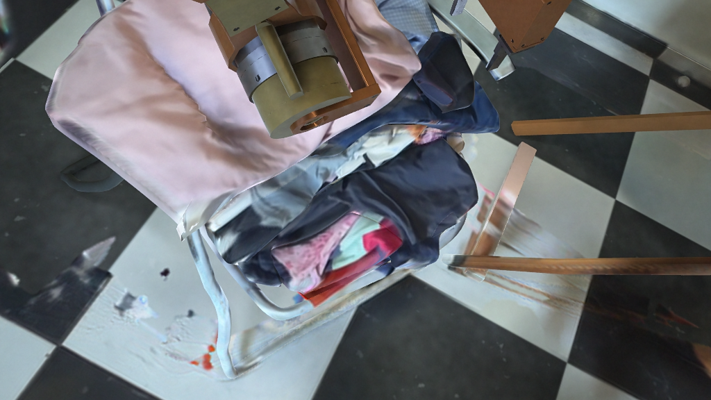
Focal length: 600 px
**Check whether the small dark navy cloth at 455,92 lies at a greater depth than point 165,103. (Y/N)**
Y.

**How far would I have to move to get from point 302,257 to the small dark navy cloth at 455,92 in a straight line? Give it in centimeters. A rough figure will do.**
Roughly 30 centimeters.

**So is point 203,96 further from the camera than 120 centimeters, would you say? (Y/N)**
N.

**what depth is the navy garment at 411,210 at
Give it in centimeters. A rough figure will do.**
Roughly 87 centimeters.

